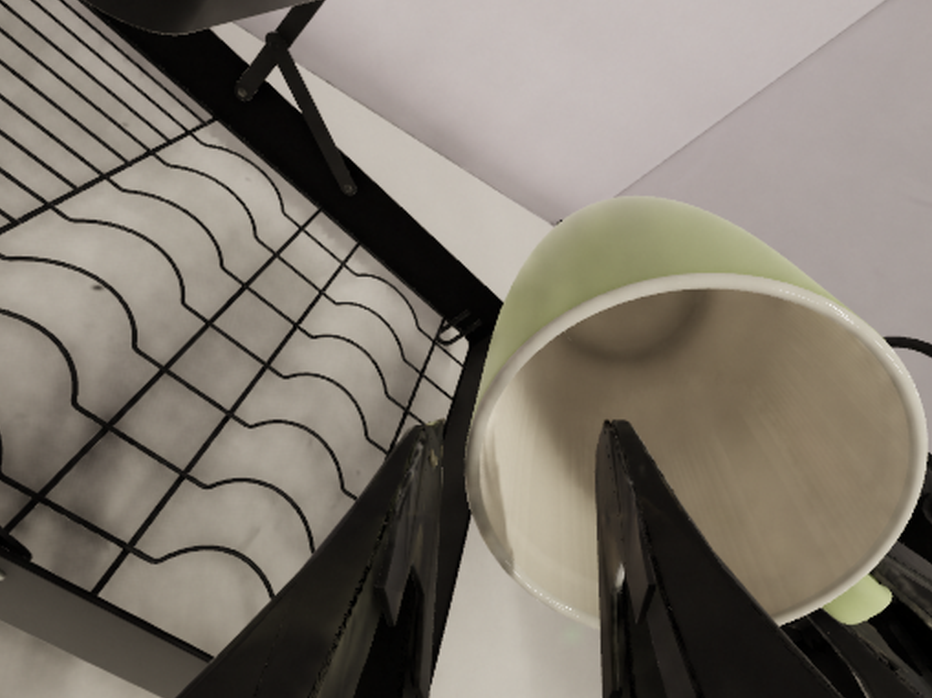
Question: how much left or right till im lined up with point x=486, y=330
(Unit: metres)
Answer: 0.031 m to the left or so.

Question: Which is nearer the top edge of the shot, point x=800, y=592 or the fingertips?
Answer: The fingertips are closer to the top edge than point x=800, y=592.

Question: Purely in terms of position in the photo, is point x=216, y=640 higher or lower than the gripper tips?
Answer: Point x=216, y=640 is lower in the photo.

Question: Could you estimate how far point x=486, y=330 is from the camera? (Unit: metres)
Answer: Estimated at 0.447 m.

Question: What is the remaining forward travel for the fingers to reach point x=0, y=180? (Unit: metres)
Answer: Estimated 0.191 m.

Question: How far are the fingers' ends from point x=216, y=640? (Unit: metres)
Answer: It measures 0.239 m.

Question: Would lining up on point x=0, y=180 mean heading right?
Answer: nope

